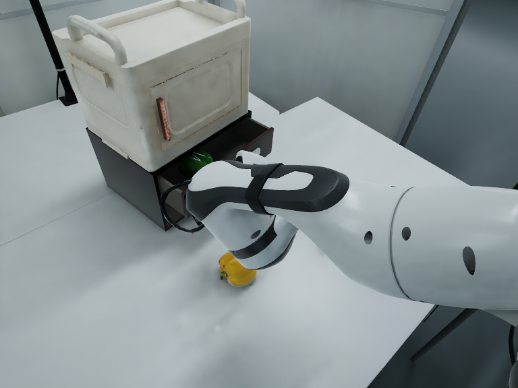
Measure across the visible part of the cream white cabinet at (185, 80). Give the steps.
Actual size ≈ 40.4 cm
Edges: (76, 99), (248, 70)
Size in pixels = √((248 − 76)² + (99 − 70)²) = 174 px
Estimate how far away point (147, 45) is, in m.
0.711
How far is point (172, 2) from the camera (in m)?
0.854
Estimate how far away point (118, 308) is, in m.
0.763
